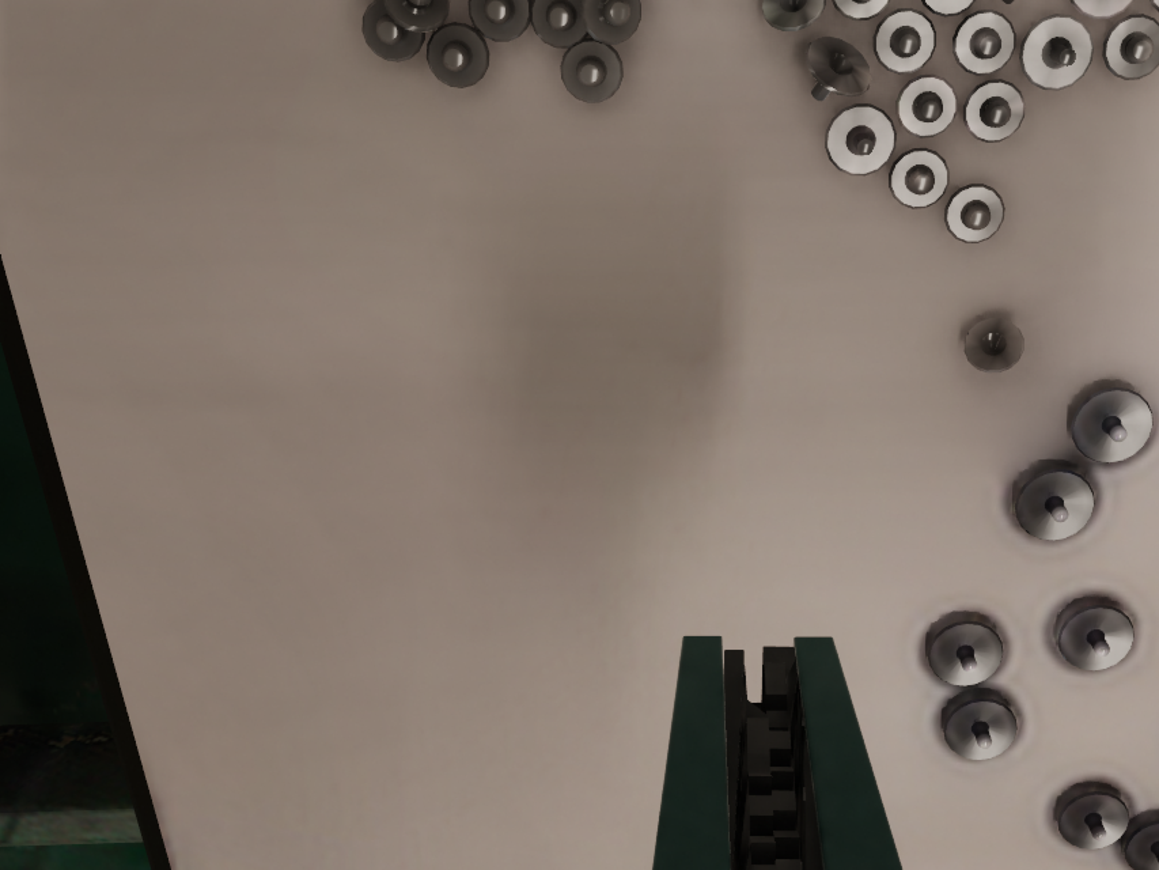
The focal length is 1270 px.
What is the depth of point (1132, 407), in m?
0.188
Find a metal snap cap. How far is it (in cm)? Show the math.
Position in the image: (1079, 639)
Opposite edges: (1058, 637), (1134, 637)
Span in pixels = 1134 - 1058 = 76 px
True span ≈ 1.2 cm
Depth = focal length × true span / span in pixels = 1270 × 1.2 / 76 = 20.1 cm
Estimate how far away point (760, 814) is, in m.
0.106
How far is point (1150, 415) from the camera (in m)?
0.188
